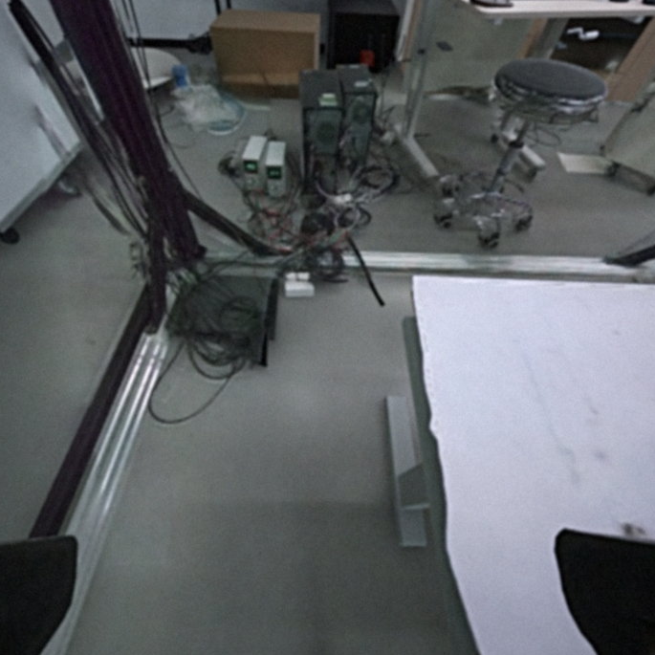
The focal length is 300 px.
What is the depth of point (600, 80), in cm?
100.1
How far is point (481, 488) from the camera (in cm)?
31.7
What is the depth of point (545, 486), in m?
0.319
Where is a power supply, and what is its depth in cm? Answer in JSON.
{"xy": [278, 178], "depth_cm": 144.8}
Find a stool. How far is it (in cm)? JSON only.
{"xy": [526, 98], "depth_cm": 96.5}
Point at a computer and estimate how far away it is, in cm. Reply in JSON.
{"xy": [318, 171], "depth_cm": 143.8}
